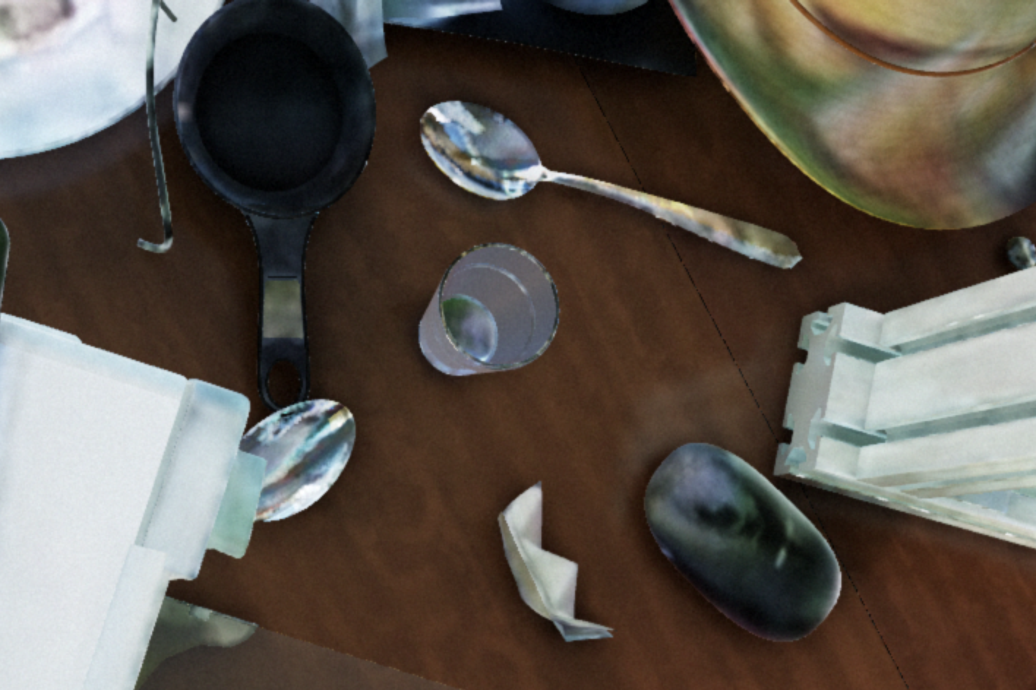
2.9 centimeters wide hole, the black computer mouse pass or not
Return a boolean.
false
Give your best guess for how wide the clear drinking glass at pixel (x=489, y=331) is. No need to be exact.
roughly 5 centimeters
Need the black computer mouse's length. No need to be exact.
roughly 10 centimeters
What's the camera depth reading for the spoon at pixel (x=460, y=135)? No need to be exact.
roughly 67 centimeters
